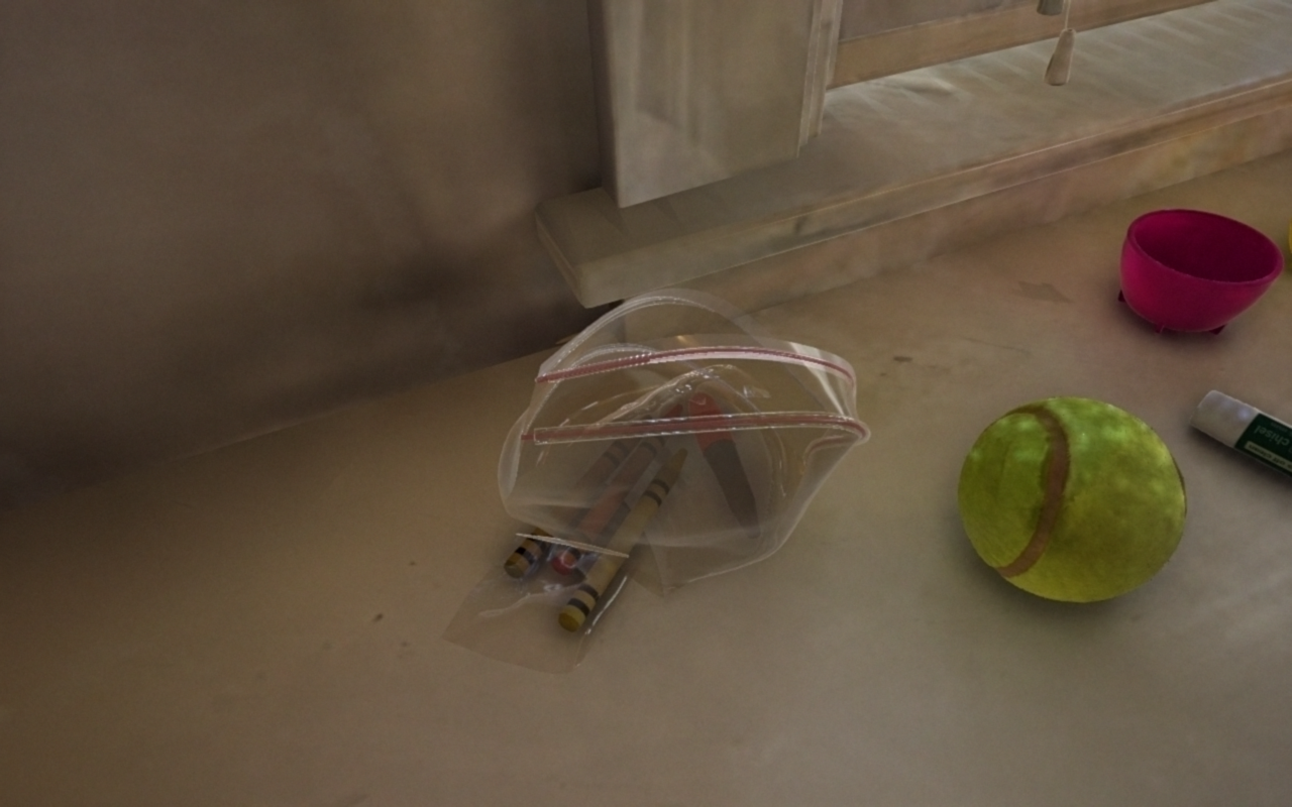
<question>will need to grip the clear plastic bag, how wide is it
[cm] Answer in a sentence.</question>
<answer>It's about 9.1 cm across.</answer>
<question>Distance between the clear plastic bag at x=745, y=417 and the marker at x=1251, y=422 please
[cm] Tell me briefly.</question>
<answer>Around 22.2 cm.</answer>
<question>Which lies at the greater depth: the green tennis ball or the clear plastic bag? Answer in a sentence.</question>
<answer>That would be the green tennis ball.</answer>
<question>Depth to the magenta bowl, please. [cm] Tell me briefly.</question>
<answer>Roughly 37.0 cm from the viewpoint.</answer>
<question>How distant is the green tennis ball at x=1094, y=539 from the magenta bowl at x=1215, y=250? [cm] Answer in a sentence.</question>
<answer>My estimate is 22.2 cm.</answer>
